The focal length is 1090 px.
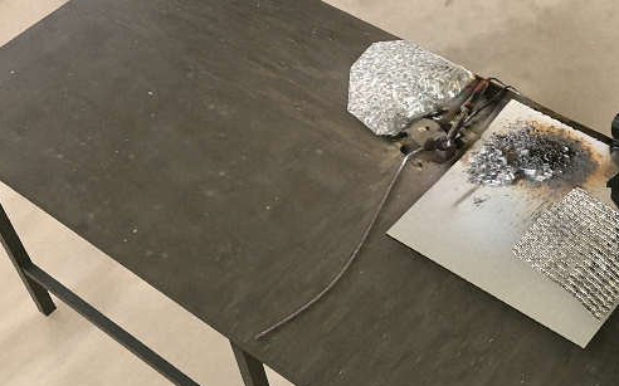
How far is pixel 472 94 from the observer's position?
2604 millimetres

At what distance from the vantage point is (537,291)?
2202 mm

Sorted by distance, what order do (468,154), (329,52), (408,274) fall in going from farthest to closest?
(329,52)
(468,154)
(408,274)

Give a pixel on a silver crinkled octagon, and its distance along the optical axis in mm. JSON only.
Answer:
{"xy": [398, 98], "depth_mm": 2631}

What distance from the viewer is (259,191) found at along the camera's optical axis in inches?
99.47

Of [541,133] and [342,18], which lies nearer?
[541,133]

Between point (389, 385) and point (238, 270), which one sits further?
point (238, 270)

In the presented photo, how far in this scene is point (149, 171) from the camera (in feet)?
8.586

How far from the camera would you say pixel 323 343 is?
2.227 metres

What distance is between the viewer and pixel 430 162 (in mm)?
2513

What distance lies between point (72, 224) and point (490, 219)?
0.945 meters

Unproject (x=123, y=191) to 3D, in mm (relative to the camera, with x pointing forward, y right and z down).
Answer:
(2585, -425, -3)

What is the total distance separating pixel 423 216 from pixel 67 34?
3.895 ft

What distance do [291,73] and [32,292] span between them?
1.175 metres

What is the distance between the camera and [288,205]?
2.487m

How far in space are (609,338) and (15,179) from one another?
142.7cm

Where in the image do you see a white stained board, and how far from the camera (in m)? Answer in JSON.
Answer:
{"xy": [534, 176], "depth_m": 2.401}

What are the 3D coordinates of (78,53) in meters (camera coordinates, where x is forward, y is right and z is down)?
(2.938, -0.601, -0.367)

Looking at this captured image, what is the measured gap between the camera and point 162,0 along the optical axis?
3.044 metres
